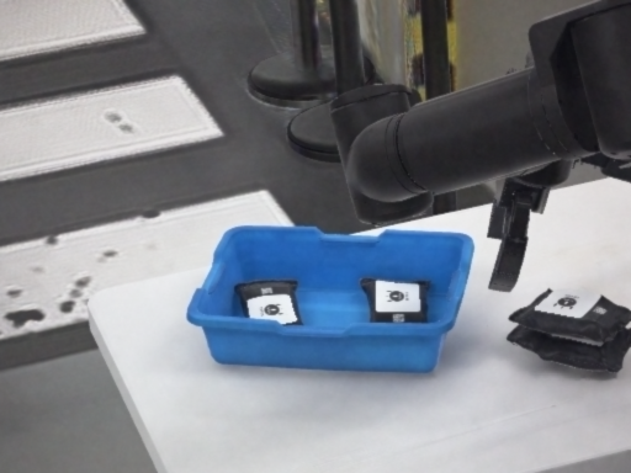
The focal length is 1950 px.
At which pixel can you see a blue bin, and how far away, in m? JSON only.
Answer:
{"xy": [345, 303], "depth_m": 2.443}

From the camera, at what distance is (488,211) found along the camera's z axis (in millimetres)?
2643

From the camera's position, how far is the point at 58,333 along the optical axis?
392.8 centimetres

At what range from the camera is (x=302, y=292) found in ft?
8.122

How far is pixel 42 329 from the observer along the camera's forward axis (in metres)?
3.945

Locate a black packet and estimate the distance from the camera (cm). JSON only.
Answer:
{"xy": [562, 320], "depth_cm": 225.1}

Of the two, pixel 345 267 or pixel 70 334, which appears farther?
pixel 70 334

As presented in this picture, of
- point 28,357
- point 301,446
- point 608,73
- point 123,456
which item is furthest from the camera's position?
point 28,357

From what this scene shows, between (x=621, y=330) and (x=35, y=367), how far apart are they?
1788 mm

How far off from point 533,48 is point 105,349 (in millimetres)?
925

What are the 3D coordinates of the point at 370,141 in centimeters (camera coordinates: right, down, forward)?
(5.0, -8.7, 178.0)

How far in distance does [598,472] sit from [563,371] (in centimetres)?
17.9

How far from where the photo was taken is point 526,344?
89.55 inches

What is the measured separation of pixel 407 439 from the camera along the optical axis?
217.2cm

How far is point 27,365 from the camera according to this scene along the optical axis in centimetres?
382.5

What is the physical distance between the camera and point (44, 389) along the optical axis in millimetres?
3740

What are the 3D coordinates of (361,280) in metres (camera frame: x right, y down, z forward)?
(0.058, 0.055, 2.438)

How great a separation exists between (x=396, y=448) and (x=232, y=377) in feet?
0.831

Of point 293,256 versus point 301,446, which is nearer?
point 301,446
